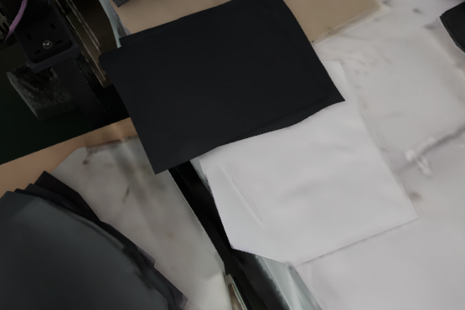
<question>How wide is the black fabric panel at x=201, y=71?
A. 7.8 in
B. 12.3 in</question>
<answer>B</answer>
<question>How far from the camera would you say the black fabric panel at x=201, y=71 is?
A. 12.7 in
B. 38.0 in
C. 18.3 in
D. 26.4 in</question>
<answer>D</answer>
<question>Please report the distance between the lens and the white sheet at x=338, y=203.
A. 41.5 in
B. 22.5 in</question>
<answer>B</answer>
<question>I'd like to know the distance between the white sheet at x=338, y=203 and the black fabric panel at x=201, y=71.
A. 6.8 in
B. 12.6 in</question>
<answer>B</answer>
